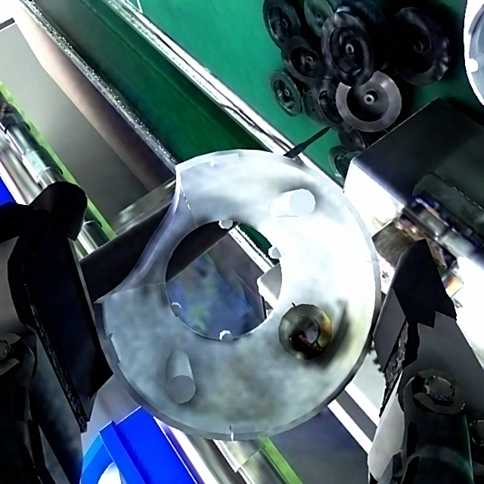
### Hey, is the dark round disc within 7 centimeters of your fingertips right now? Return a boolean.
false

